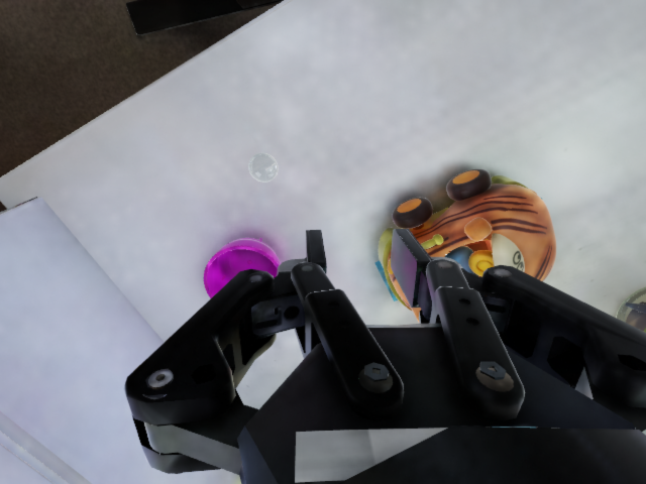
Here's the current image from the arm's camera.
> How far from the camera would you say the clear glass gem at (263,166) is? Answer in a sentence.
The clear glass gem at (263,166) appears at a camera distance of 10 in.
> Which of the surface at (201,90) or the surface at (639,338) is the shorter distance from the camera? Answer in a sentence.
Of the surface at (201,90) and the surface at (639,338), the lower depth value goes to the surface at (639,338).
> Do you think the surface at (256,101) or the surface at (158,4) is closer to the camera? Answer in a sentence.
In the depth comparison of the surface at (256,101) and the surface at (158,4), the closer one is the surface at (256,101).
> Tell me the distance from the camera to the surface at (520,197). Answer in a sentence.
Seen from the camera, the surface at (520,197) lies at a depth of 9 in.
